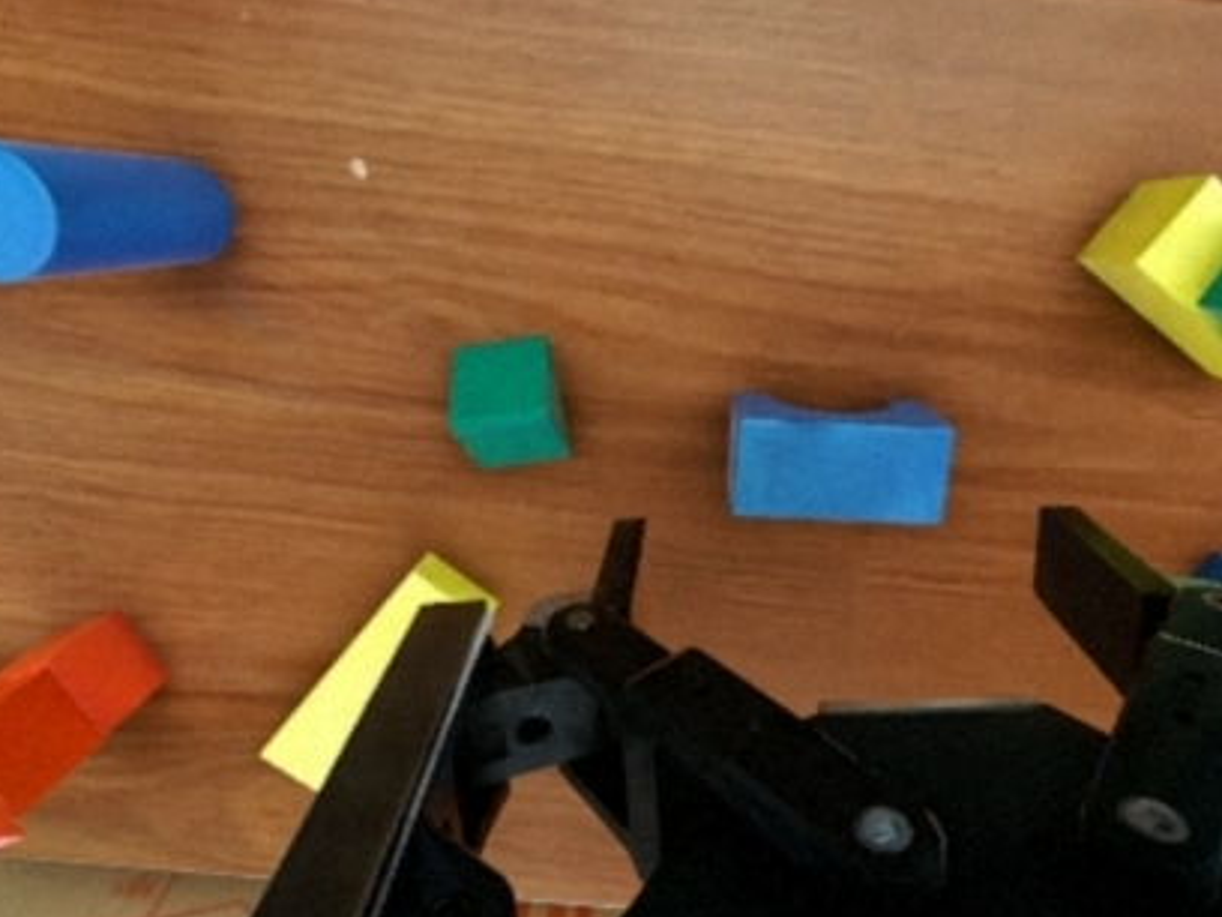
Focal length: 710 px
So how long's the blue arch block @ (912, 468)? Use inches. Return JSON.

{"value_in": 2.4}

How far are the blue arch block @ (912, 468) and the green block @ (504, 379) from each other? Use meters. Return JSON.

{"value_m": 0.120}

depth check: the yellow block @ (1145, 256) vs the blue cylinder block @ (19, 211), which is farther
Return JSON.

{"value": "yellow block"}

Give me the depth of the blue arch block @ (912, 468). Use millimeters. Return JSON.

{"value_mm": 200}

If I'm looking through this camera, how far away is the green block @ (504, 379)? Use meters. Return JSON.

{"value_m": 0.211}

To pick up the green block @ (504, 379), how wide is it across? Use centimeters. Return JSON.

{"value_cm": 3.2}

